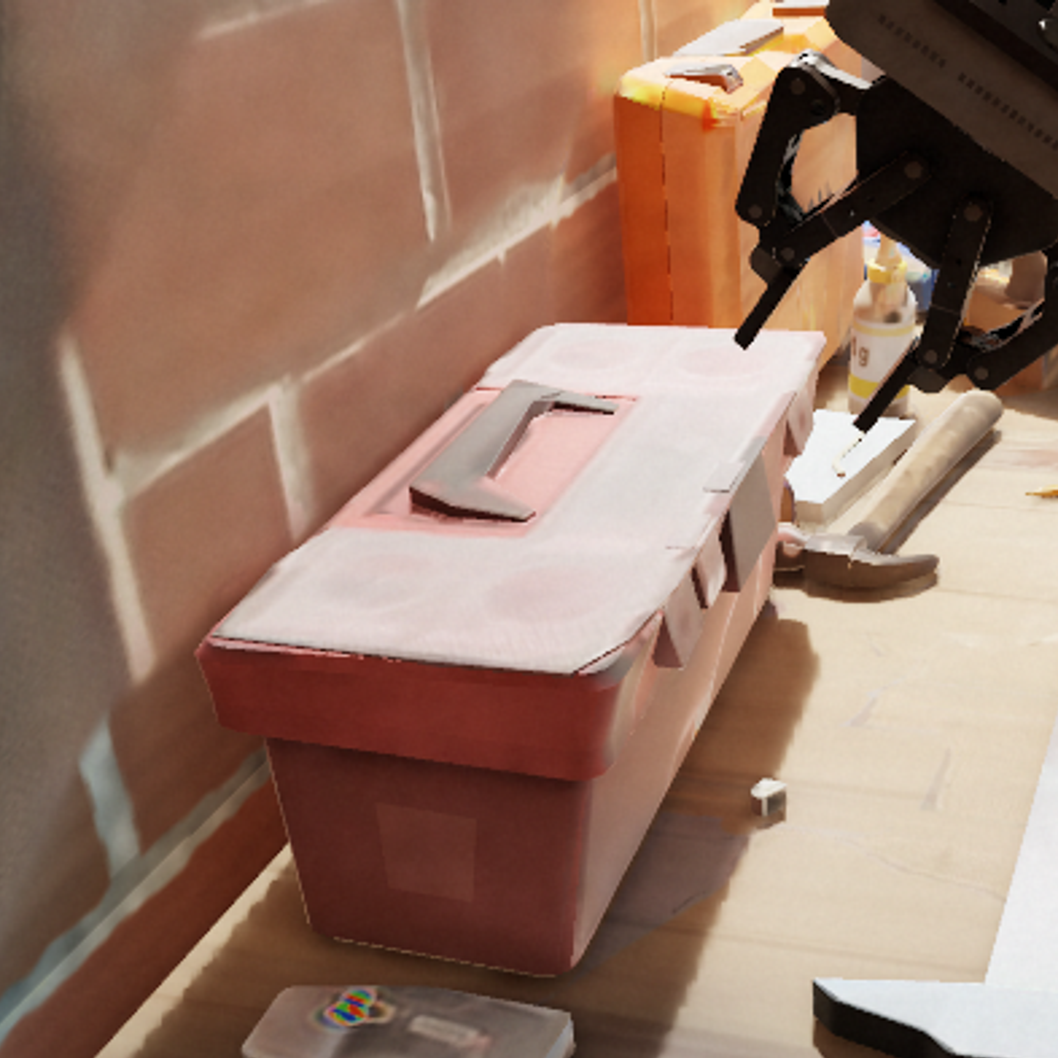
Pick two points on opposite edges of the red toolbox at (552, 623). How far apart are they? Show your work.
Real size ≈ 20.6 cm
Endpoints: (336, 512), (710, 705)
Size in the image = √((710 - 336)² + (705 - 512)²) = 421 px
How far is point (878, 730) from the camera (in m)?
0.811
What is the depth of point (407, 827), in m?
0.661
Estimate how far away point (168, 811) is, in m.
0.675
